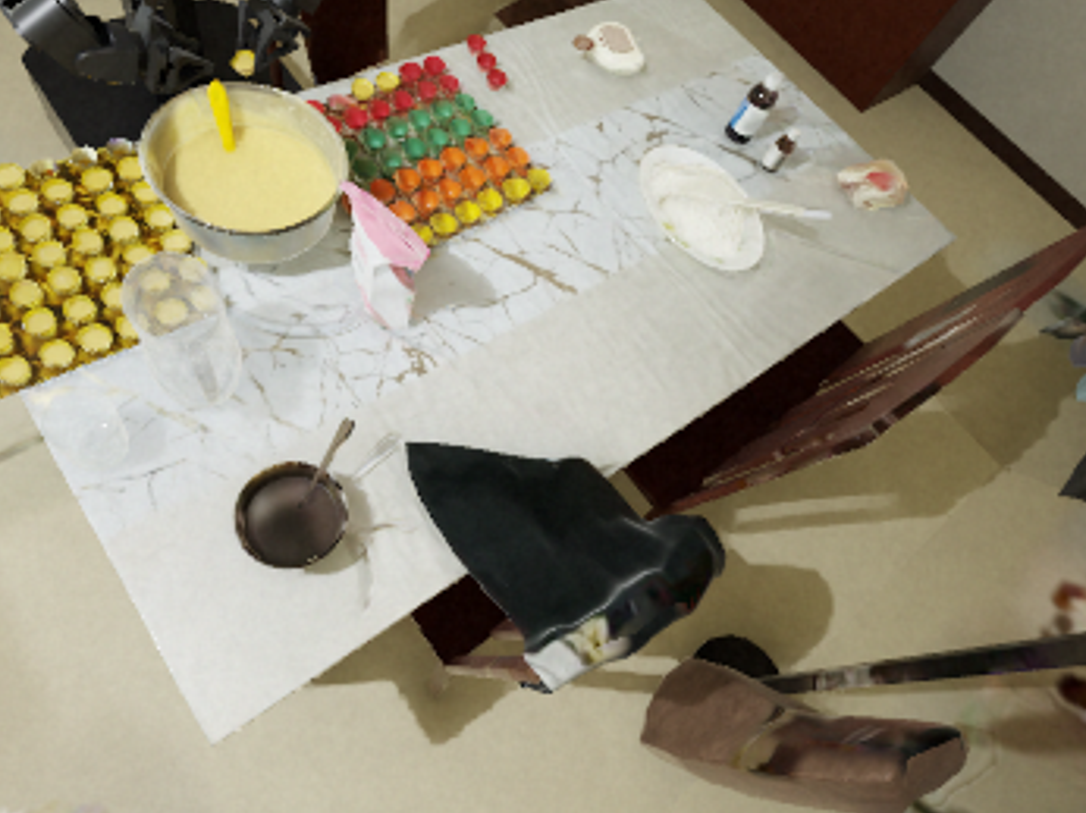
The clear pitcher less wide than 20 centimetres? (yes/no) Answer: Yes.
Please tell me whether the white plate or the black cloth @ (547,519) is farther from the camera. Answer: The white plate.
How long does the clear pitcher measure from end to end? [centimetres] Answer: Around 19.2 centimetres.
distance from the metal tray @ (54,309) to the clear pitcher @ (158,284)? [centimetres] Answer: Around 21.8 centimetres.
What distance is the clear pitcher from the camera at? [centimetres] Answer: Around 85.9 centimetres.
